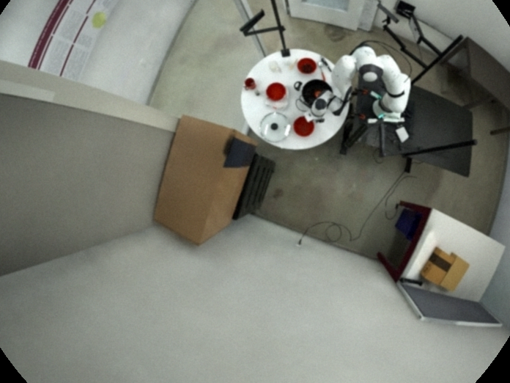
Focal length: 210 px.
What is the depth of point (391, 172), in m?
2.01
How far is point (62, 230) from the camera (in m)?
0.59
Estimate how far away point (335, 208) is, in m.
2.20
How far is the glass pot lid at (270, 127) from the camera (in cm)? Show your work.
Physical size ≈ 24.6 cm
Edges: (259, 127), (290, 127)
Apparent size = 290 - 259 = 31 px
Depth = focal length * physical size / apparent size = 210 * 24.6 / 31 = 166.6 cm
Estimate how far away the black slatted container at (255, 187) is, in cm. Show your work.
Physical size ≈ 51.7 cm
Edges: (245, 215), (266, 157)
Apparent size = sqrt((266 - 245)^2 + (215 - 157)^2) = 62 px
Depth = focal length * physical size / apparent size = 210 * 51.7 / 62 = 175.1 cm
